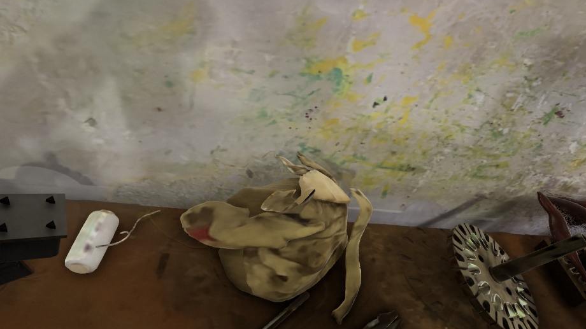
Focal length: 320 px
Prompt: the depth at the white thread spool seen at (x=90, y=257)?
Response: approx. 35.9 centimetres

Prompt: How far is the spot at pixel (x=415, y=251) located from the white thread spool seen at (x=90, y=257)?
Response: approx. 40.0 centimetres

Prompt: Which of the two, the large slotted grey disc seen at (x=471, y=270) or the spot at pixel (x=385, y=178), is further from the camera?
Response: the spot at pixel (x=385, y=178)

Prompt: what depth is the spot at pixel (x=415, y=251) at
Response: approx. 42.9 centimetres

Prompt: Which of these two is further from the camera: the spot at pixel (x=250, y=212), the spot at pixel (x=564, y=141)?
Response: the spot at pixel (x=564, y=141)

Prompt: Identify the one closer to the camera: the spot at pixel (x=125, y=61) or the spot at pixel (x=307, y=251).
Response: the spot at pixel (x=307, y=251)

